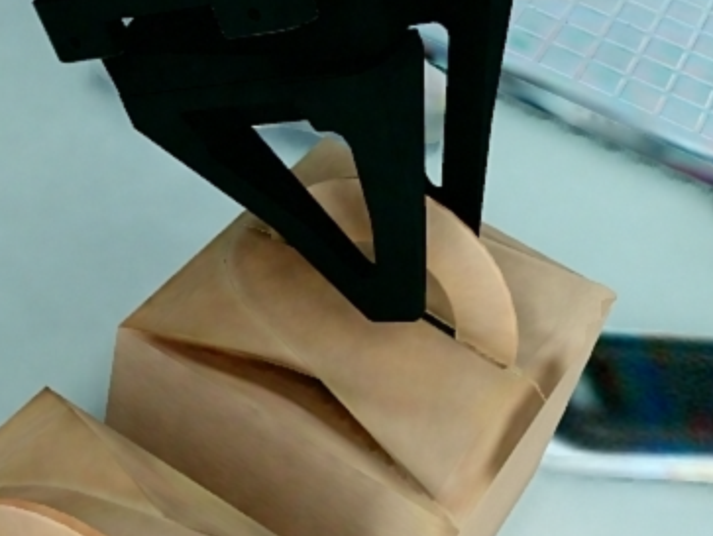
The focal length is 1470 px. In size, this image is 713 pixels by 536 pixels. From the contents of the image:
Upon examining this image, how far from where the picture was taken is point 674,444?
0.463m

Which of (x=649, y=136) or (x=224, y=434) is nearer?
(x=224, y=434)

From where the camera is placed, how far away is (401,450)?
1.126 ft

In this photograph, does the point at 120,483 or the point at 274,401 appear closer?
the point at 120,483

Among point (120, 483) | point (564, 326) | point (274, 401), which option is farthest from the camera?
point (564, 326)

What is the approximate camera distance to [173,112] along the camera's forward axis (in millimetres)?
311

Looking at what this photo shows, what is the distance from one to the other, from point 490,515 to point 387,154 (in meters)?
0.125

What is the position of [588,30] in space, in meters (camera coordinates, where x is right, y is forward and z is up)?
(0.098, 0.612, 0.100)

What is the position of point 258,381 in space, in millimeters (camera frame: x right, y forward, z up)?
(-23, 353, -27)

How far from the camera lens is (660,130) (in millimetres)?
573

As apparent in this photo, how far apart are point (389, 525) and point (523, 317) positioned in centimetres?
6.8

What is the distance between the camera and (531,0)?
61.9 cm

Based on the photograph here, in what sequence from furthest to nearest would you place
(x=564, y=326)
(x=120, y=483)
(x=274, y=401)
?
(x=564, y=326), (x=274, y=401), (x=120, y=483)

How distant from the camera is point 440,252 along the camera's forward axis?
35.9cm

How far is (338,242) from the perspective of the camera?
0.337 m

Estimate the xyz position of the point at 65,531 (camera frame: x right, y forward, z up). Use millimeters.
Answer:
(-52, 273, -48)

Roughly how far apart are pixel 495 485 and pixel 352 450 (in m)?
0.039

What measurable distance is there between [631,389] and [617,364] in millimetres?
10

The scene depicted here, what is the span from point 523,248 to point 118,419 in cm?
11.8

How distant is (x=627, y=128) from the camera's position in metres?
0.570

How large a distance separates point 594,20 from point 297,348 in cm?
31.3

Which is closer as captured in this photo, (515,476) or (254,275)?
(254,275)

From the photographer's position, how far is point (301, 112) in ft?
0.972
